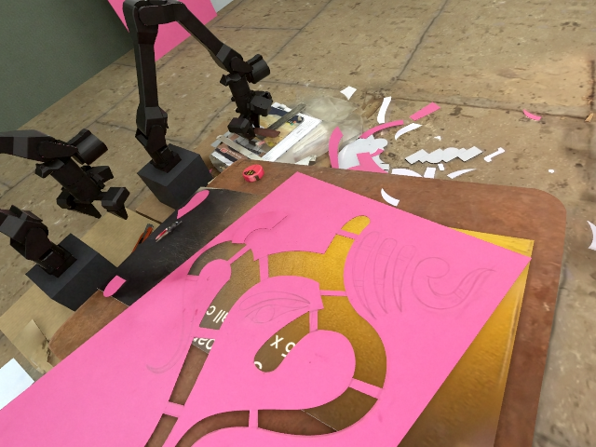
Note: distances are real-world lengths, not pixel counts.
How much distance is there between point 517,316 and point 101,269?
2.946 feet

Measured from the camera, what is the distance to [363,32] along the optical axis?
157.4 cm

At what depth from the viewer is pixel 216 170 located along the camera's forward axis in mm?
1157

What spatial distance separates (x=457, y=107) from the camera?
1136mm

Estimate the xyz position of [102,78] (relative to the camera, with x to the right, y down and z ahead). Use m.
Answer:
(-1.072, -0.796, 1.865)

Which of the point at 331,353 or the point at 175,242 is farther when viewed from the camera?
the point at 175,242

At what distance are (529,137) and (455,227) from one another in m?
0.63

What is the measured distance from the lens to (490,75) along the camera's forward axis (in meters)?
1.20

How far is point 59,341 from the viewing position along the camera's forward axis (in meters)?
0.68

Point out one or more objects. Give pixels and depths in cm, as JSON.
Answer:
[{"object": "large pink stencil sheet", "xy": [466, 280], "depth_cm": 50.7}, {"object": "plastic bag", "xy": [316, 142], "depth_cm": 110.6}, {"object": "gold board", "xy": [479, 379], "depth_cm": 41.1}, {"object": "white printed paper sheet", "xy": [293, 135], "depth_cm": 113.4}]

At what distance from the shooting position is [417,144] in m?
1.07

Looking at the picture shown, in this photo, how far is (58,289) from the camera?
802 mm

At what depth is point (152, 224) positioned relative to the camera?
3.435ft

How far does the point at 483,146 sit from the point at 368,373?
2.755 feet

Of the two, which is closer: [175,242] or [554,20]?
[175,242]

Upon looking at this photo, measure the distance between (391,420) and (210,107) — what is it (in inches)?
53.94

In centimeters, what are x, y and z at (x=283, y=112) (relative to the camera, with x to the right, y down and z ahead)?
(-5.2, -40.1, 122.2)

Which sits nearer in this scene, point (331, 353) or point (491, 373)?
point (491, 373)
